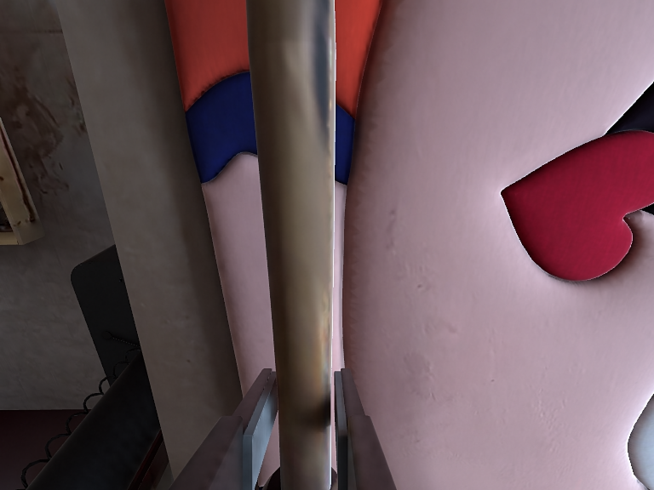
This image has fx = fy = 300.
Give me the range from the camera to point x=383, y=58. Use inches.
It's 5.5 in away.
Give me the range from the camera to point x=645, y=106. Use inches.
It's 5.9 in away.
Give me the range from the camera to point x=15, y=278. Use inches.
It's 53.1 in away.
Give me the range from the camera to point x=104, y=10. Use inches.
It's 6.0 in away.
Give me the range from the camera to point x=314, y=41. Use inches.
It's 2.9 in away.
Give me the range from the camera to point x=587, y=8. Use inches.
It's 5.1 in away.
